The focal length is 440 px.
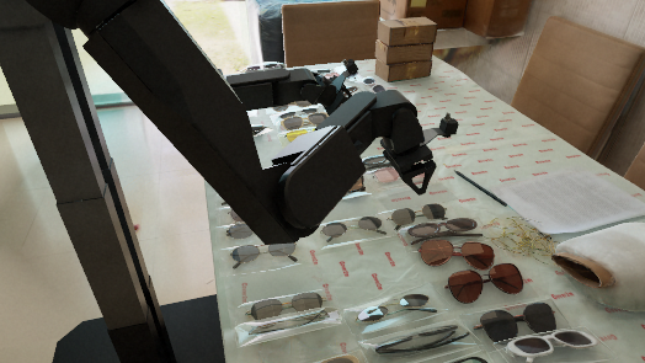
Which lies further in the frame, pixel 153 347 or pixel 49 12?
pixel 153 347

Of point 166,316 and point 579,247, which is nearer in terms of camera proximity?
point 579,247

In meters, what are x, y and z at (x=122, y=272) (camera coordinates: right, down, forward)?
(-0.383, 0.175, 0.832)

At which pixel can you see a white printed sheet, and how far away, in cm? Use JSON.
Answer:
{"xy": [590, 195], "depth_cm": 103.2}

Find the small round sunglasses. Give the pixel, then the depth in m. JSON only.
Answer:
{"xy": [406, 215], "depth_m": 0.932}

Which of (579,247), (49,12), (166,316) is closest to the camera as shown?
(49,12)

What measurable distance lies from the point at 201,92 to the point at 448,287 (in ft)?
1.795

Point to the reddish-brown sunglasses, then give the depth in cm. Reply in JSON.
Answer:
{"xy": [510, 282], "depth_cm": 77.8}

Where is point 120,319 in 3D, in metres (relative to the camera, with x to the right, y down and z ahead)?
(-0.417, 0.284, 0.893)

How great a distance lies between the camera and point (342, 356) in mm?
639

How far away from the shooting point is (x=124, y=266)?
0.826 metres

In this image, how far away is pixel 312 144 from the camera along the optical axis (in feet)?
1.959

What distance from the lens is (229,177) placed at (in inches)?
20.35

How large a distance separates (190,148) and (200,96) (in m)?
0.064

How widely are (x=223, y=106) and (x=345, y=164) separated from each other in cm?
19.4

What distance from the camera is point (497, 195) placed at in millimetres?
1030

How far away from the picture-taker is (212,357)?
4.078ft

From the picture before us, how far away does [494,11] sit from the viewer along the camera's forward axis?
6.370ft

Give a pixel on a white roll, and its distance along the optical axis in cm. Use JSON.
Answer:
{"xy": [604, 262], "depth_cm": 74.0}

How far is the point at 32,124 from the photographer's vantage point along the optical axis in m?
0.646

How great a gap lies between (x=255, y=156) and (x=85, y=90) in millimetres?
405
